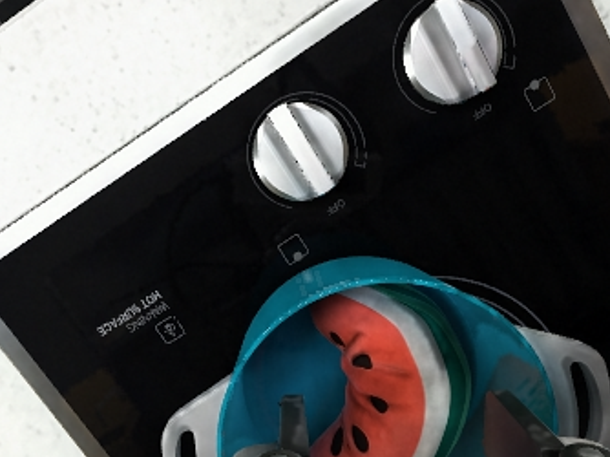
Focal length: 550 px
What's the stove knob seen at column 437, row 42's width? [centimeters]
About 4.1 centimeters.

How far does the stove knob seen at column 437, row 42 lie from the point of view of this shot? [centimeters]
About 22.1 centimeters.

